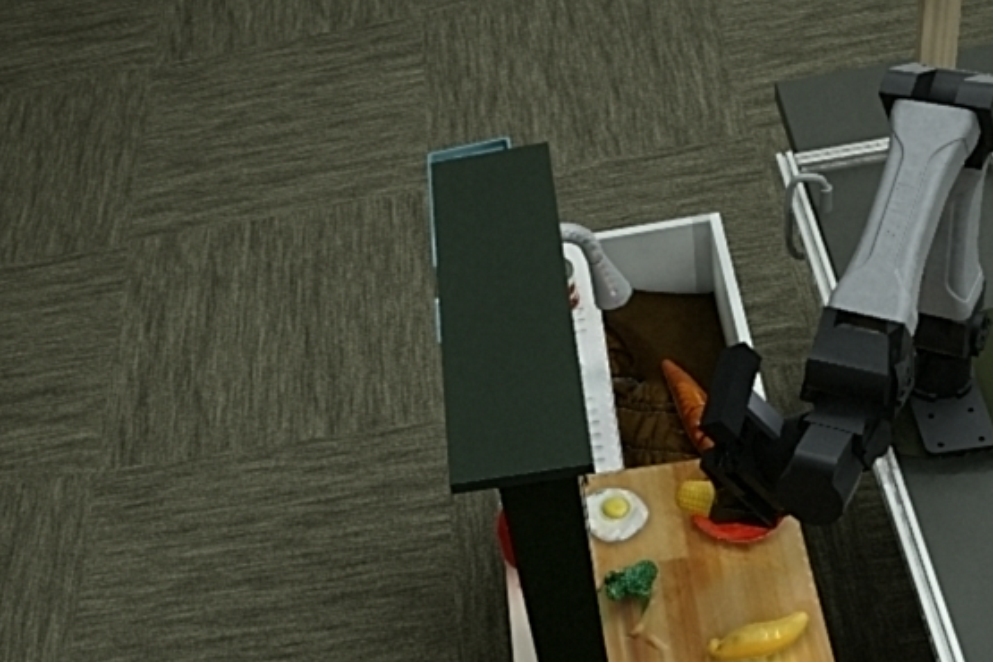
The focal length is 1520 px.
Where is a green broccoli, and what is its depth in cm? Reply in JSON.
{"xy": [618, 582], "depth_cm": 148.6}
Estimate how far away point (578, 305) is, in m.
1.791
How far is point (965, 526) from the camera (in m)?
1.507
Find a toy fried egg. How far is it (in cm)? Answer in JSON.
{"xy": [625, 512], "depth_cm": 157.0}
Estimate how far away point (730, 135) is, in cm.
280.5
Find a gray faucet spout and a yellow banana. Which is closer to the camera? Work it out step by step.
Gray faucet spout: at (605, 290), depth ≈ 161.2 cm
Yellow banana: at (734, 645), depth ≈ 142.3 cm
Depths: 142.3 < 161.2
Closer to the camera: yellow banana
